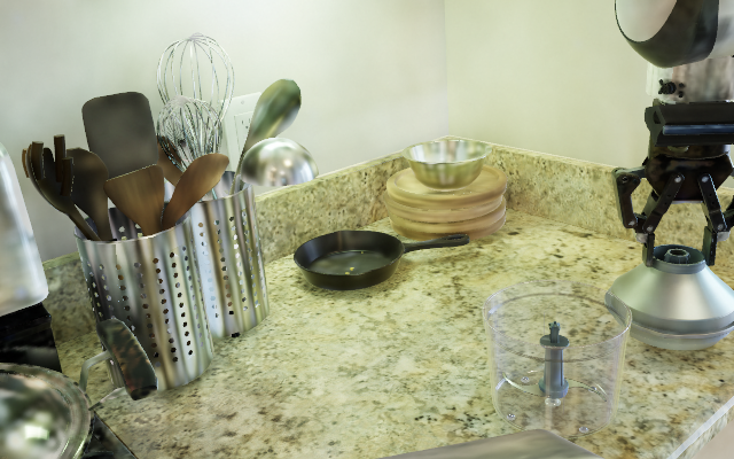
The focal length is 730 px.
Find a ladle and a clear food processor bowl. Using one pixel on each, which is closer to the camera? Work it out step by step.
Ladle: at (284, 164), depth ≈ 77.8 cm
Clear food processor bowl: at (553, 404), depth ≈ 64.9 cm
Compare the depths: 64.9 < 77.8
Closer to the camera: clear food processor bowl
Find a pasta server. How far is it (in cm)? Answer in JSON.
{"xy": [52, 189], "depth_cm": 68.4}
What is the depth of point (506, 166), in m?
1.219
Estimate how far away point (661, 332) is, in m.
0.730
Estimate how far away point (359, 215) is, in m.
1.202
